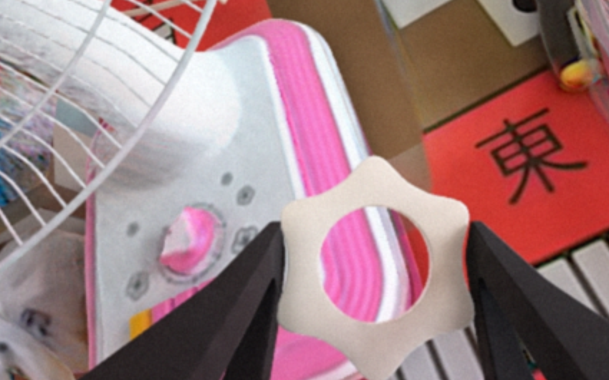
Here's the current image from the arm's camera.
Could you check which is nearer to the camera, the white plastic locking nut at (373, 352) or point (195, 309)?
point (195, 309)
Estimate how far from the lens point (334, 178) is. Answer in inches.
11.7 in
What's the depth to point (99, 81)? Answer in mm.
292 mm
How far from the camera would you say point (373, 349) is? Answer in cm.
12.1 cm
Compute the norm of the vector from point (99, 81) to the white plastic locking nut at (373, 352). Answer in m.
0.245 m
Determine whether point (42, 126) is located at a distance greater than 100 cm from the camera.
no
